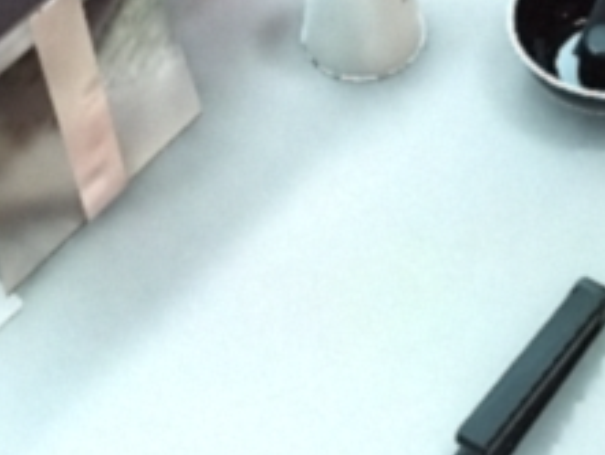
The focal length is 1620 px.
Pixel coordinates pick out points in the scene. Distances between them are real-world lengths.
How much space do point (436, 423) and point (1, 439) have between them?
9.21 inches

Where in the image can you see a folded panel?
[88,64]

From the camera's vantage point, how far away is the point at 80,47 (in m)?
0.850

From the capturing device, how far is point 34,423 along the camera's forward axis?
87.8 cm

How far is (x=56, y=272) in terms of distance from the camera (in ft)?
3.065

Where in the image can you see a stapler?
(568,322)

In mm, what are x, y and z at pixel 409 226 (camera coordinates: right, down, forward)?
(61, -1, 933)

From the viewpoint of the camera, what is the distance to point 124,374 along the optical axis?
892 mm

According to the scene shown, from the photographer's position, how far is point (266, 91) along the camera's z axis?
0.999m

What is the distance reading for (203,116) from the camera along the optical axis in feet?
3.254

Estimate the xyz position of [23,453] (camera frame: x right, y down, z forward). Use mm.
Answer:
(-150, 121, 868)

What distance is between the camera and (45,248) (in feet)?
3.083

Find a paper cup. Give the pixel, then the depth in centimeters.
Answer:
[362, 31], 96.6 centimeters

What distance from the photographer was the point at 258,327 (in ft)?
2.959
